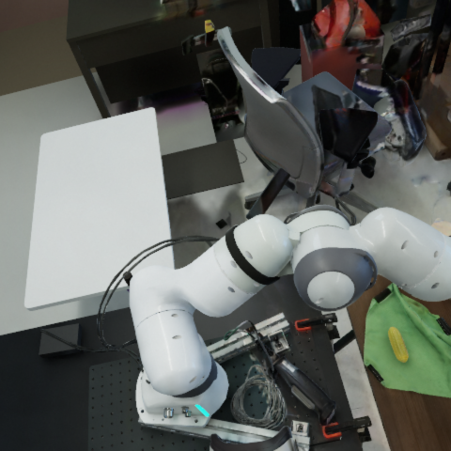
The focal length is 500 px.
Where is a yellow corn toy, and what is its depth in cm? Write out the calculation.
Pixel: (396, 334)
Edges: (391, 327), (405, 362)
Apparent size = sqrt((405 - 391)^2 + (362 - 327)^2) = 38 px
True size ≈ 9.2 cm
Depth = focal length * true size / apparent size = 500 * 9.2 / 38 = 121.1 cm
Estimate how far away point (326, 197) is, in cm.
250.0
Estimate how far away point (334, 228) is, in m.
0.798
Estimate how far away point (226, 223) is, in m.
2.517
